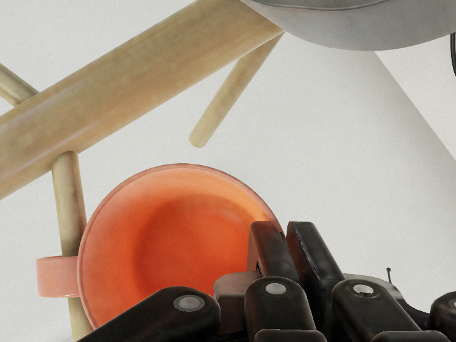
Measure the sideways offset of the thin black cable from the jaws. right: 204 mm
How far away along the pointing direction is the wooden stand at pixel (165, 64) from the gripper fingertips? 37 mm
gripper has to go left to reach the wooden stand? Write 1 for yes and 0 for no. 1
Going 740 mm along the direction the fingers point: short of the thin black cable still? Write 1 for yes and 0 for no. 0
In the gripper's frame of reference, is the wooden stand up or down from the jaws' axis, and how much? up: 46 mm
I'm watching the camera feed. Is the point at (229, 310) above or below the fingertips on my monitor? below
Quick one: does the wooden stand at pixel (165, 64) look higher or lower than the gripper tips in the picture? higher
